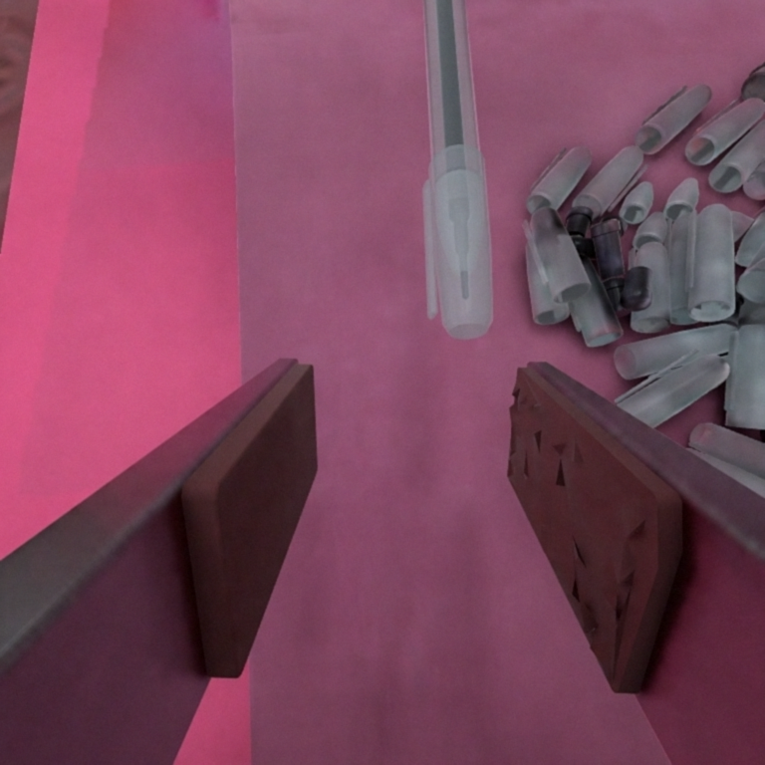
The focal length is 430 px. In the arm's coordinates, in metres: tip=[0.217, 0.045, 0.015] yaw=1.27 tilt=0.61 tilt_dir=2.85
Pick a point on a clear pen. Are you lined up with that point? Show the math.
Clear pen: pixel (447, 30)
Spot straight below the gripper: (404, 460)
Gap right in the image ≈ 0.007 m
Gap up in the image ≈ 0.080 m
Image right, in the arm's axes = (cos(yaw), sin(yaw)) = (cos(1.27), sin(1.27)) = (0.296, 0.955)
Image up, in the arm's axes = (-sin(yaw), cos(yaw)) = (-0.955, 0.296)
Move = gap right · image right + gap up · image up = 0.007 · (0.296, 0.955) + 0.080 · (-0.955, 0.296) = (-0.074, 0.030) m
New position = tip + move = (0.217, 0.045) + (-0.074, 0.030) = (0.143, 0.075) m
Distance to move = √((-0.074)² + 0.030²) = 0.080 m
Lined up (within 0.02 m)? 0.080 ≥ 0.02, so no
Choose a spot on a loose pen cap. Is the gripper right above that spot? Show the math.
Loose pen cap: pixel (570, 165)
Spot straight below the gripper: (404, 460)
Gap right in the image ≈ 0.056 m
Gap up in the image ≈ 0.101 m
Image right, in the arm's axes = (cos(yaw), sin(yaw)) = (cos(1.27), sin(1.27)) = (0.296, 0.955)
Image up, in the arm's axes = (-sin(yaw), cos(yaw)) = (-0.955, 0.296)
Move = gap right · image right + gap up · image up = 0.056 · (0.296, 0.955) + 0.101 · (-0.955, 0.296) = (-0.080, 0.083) m
New position = tip + move = (0.217, 0.045) + (-0.080, 0.083) = (0.137, 0.128) m
Distance to move = √((-0.080)² + 0.083²) = 0.115 m
Lined up (within 0.02 m)? 0.115 ≥ 0.02, so no
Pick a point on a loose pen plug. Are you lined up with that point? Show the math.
Loose pen plug: pixel (575, 214)
Spot straight below the gripper: (404, 460)
Gap right in the image ≈ 0.057 m
Gap up in the image ≈ 0.084 m
Image right, in the arm's axes = (cos(yaw), sin(yaw)) = (cos(1.27), sin(1.27)) = (0.296, 0.955)
Image up, in the arm's axes = (-sin(yaw), cos(yaw)) = (-0.955, 0.296)
Move = gap right · image right + gap up · image up = 0.057 · (0.296, 0.955) + 0.084 · (-0.955, 0.296) = (-0.063, 0.079) m
New position = tip + move = (0.217, 0.045) + (-0.063, 0.079) = (0.154, 0.124) m
Distance to move = √((-0.063)² + 0.079²) = 0.101 m
Lined up (within 0.02 m)? 0.101 ≥ 0.02, so no
